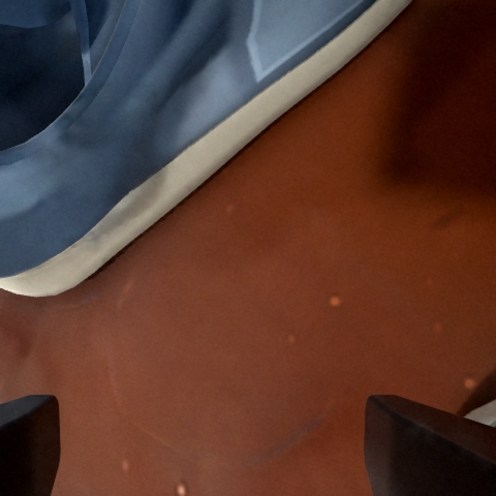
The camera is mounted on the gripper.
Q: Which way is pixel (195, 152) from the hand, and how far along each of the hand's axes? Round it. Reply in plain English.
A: 1 centimeter to the left, 4 centimeters up and 15 centimeters forward from the fingertips.
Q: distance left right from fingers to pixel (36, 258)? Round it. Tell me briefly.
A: 6 centimeters to the left, roughly.
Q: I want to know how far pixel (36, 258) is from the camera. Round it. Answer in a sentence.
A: That's 21 centimeters.
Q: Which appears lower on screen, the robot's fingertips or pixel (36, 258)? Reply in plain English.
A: In the picture, the robot's fingertips appear lower than pixel (36, 258).
